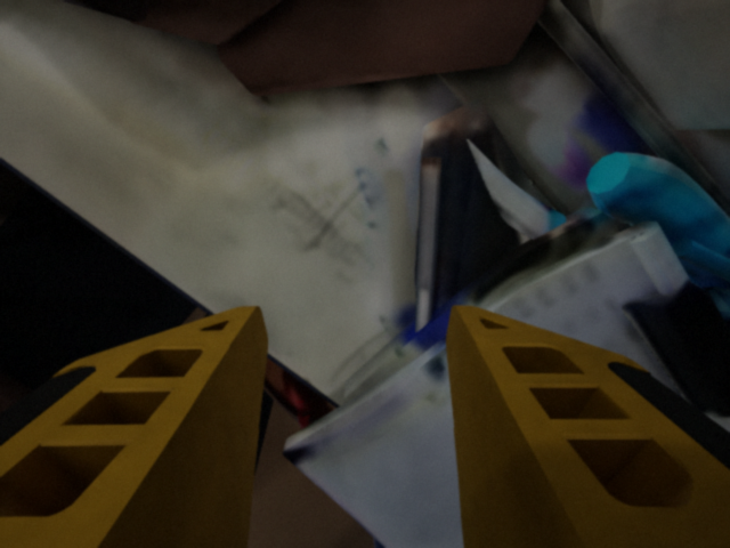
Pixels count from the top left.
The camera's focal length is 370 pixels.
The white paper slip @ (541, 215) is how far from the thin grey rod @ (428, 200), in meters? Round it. ~0.04 m
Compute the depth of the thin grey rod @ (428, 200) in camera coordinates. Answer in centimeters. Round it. ~12 cm
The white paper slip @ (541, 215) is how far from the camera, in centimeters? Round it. ~13 cm
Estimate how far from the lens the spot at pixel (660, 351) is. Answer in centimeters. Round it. ~12 cm
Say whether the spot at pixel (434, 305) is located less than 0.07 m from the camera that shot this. No
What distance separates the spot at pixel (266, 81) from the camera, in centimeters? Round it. ~11 cm
